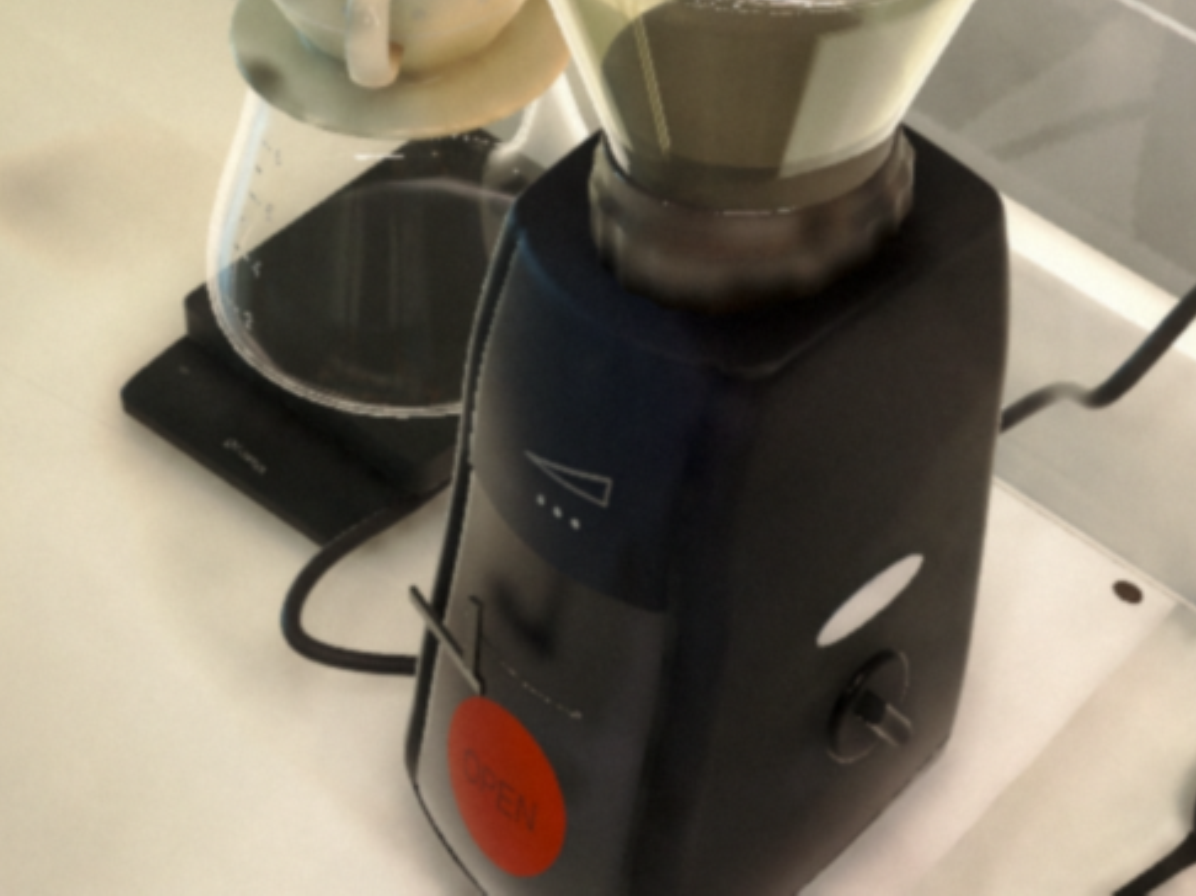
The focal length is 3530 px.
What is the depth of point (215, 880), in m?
1.053
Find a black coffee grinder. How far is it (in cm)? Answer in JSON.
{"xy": [820, 348], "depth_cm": 90.8}
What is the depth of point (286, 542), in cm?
115.6
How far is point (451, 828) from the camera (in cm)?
104.0
